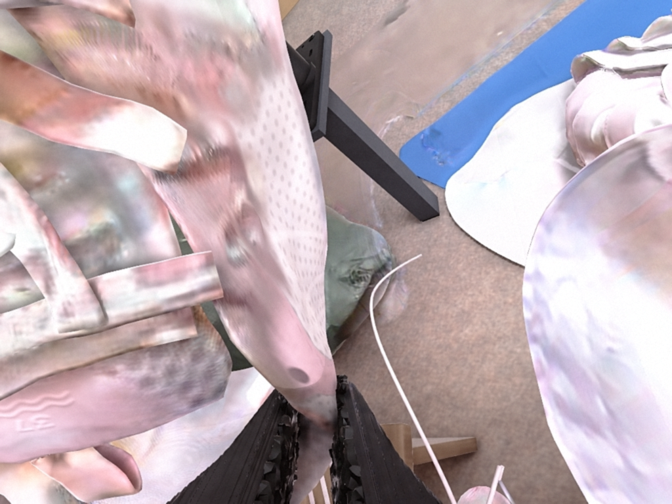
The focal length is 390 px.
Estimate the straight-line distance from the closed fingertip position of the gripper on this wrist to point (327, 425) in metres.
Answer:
0.017

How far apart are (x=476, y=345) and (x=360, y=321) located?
188 mm

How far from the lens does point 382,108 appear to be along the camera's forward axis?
1.037 m

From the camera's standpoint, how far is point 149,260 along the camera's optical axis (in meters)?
0.064

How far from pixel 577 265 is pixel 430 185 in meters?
0.702

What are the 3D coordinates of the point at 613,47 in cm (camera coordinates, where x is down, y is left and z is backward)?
(-30.9, -41.9, -58.4)

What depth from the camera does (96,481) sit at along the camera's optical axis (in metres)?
0.083

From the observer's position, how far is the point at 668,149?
0.107 meters

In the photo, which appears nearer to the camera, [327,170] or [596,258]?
[596,258]

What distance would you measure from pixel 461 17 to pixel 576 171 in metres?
0.597

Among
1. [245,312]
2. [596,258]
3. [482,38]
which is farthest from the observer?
[482,38]

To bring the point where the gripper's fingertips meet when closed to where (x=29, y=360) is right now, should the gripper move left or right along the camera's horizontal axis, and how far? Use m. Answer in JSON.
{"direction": "left", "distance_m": 0.033}

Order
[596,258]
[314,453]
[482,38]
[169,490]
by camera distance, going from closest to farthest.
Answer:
[314,453]
[169,490]
[596,258]
[482,38]

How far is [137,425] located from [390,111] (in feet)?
3.399

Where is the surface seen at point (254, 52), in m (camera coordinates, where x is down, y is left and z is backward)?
(-0.045, 0.018, -0.087)

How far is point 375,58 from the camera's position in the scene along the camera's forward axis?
1175 millimetres

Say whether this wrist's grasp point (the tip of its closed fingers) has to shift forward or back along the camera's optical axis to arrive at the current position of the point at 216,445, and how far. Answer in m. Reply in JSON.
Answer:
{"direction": "forward", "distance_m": 0.037}

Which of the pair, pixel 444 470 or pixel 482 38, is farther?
pixel 482 38

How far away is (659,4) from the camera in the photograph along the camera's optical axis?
24.80 inches

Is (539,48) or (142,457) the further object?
(539,48)

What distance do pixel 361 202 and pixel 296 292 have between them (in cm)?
87.3

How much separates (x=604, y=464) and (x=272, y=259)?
5.19 inches

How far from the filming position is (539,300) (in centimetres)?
13.2

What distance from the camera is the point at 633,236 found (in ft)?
0.424

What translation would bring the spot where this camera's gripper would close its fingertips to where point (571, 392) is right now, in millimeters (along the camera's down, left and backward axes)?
(12, -86, -37)

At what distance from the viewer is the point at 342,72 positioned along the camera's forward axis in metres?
1.278

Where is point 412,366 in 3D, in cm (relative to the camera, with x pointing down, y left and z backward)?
(19.8, -13.2, -66.9)
